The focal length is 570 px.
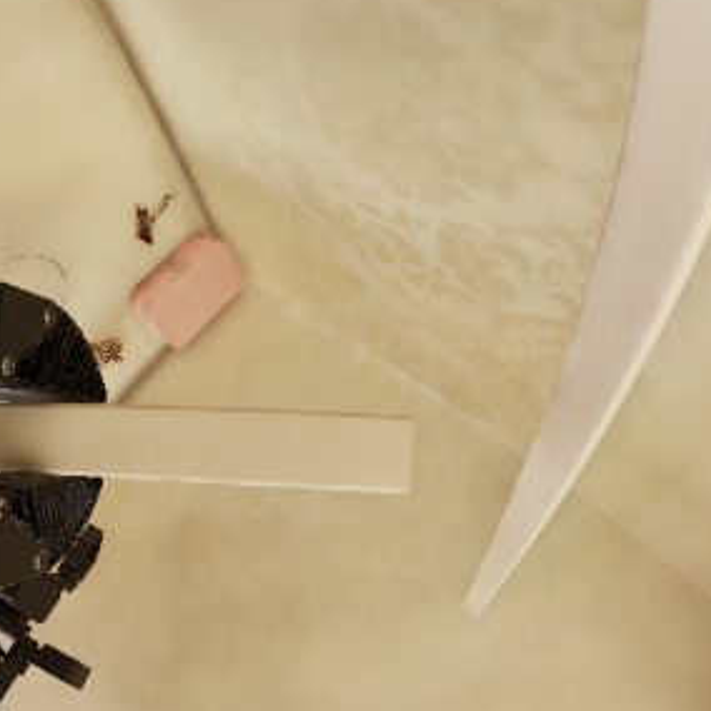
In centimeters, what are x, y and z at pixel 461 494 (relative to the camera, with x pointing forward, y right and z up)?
(68.3, 13.3, -16.5)

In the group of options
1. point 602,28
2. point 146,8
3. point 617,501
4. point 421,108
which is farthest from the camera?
point 617,501

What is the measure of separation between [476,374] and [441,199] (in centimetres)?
24.0

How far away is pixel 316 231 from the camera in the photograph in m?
0.651

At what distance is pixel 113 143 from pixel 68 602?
0.615 m

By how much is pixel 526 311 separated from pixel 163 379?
55.6cm

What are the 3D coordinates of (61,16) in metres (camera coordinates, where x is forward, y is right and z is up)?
(0.494, -0.287, 0.386)

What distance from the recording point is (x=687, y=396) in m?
0.419

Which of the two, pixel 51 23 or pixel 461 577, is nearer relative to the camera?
pixel 51 23

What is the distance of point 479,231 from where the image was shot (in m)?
0.471

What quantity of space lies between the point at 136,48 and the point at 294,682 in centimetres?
75.1

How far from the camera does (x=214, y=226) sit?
826mm

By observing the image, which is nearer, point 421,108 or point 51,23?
point 421,108

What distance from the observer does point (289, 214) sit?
660mm

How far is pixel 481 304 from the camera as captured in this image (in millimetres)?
545

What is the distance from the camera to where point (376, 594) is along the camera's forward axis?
2.070 ft

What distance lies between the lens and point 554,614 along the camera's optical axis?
592 millimetres
